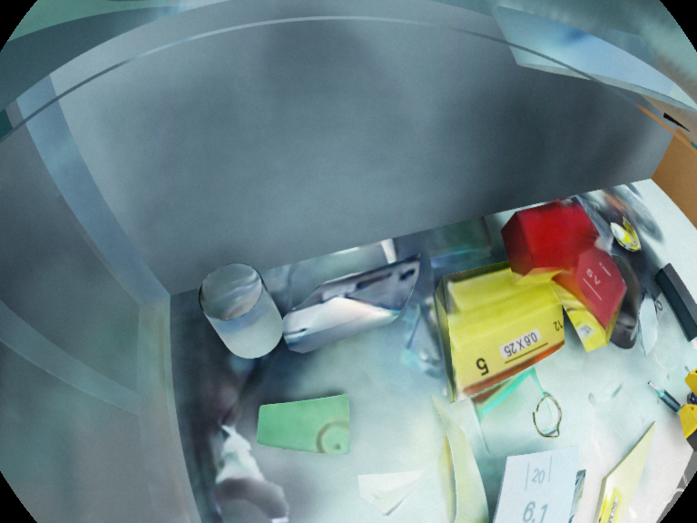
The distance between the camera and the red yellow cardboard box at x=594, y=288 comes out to 20.4 centimeters.
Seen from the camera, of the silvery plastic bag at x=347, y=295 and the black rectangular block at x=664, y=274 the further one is the black rectangular block.
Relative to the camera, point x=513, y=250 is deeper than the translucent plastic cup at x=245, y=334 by 5.7 centimeters.
